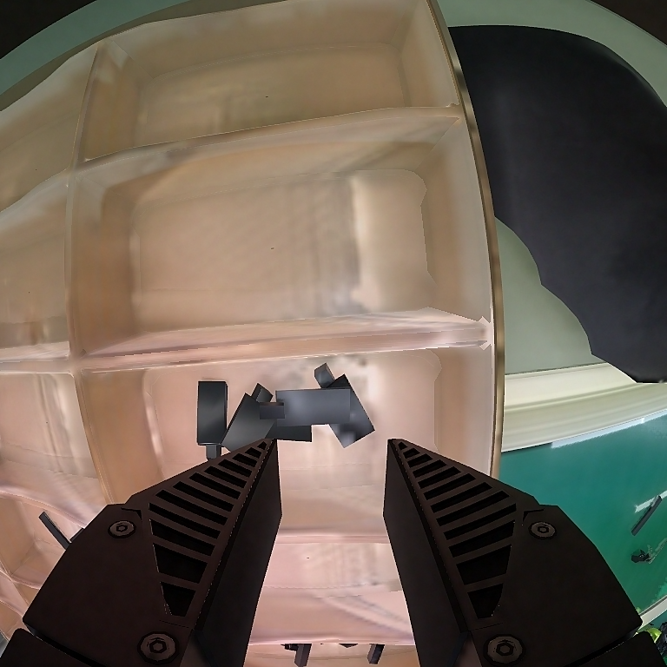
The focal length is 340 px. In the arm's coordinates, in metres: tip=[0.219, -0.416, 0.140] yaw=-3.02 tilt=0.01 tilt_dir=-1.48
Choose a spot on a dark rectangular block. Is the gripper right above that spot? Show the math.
Dark rectangular block: pixel (352, 432)
Going straight down, the gripper lands at: (332, 425)
Gap right in the image ≈ 0.009 m
Gap up in the image ≈ -0.004 m
Image right, in the arm's axes = (cos(yaw), sin(yaw)) = (cos(-3.02), sin(-3.02)) = (-0.993, -0.121)
Image up, in the arm's axes = (-sin(yaw), cos(yaw)) = (0.121, -0.993)
Move = gap right · image right + gap up · image up = 0.009 · (-0.993, -0.121) + (-0.004) · (0.121, -0.993) = (-0.009, 0.003) m
New position = tip + move = (0.219, -0.416) + (-0.009, 0.003) = (0.210, -0.413) m
Distance to move = √((-0.009)² + 0.003²) = 0.009 m
Lined up (within 0.02 m)? 0.009 < 0.02, so yes
